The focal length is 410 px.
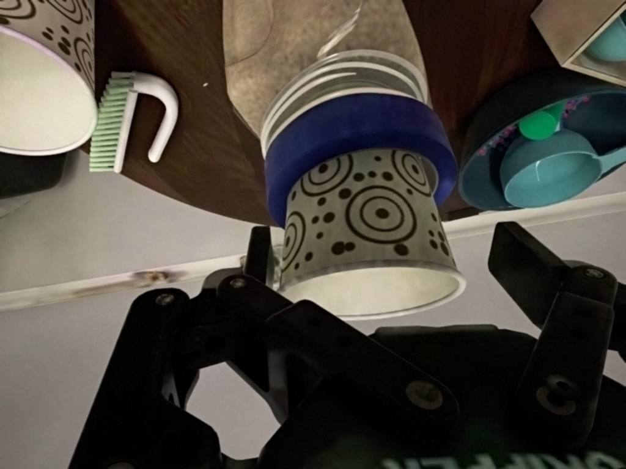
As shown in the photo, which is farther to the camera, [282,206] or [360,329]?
[360,329]

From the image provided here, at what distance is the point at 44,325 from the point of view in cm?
109.9

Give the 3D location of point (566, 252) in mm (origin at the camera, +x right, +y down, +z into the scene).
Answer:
(639, 45, 1034)

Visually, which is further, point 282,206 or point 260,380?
point 282,206

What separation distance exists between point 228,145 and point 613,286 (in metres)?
0.365

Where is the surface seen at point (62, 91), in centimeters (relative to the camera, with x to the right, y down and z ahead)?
(-15.9, -9.1, 26.0)

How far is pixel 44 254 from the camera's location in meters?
1.133

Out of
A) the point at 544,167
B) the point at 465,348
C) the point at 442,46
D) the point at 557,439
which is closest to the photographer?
the point at 557,439

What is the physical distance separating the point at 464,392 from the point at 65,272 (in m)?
1.234

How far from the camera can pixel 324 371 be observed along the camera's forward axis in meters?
0.081

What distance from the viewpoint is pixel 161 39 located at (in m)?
0.309

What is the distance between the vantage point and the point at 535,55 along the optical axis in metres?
0.366

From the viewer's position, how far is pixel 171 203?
1170 millimetres

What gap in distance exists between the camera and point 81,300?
1122mm

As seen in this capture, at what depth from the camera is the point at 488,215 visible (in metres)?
1.042

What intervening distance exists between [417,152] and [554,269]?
0.270 ft

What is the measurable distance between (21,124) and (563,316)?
0.291 metres
